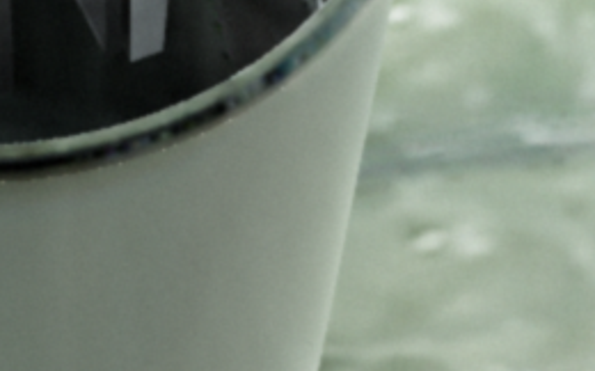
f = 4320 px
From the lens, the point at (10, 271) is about 47.8 centimeters away.
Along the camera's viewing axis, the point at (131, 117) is 60.7 centimeters out.
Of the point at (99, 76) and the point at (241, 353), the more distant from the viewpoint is the point at (99, 76).
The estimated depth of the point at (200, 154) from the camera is 46.9 centimeters.
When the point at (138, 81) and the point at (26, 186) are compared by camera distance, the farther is the point at (138, 81).
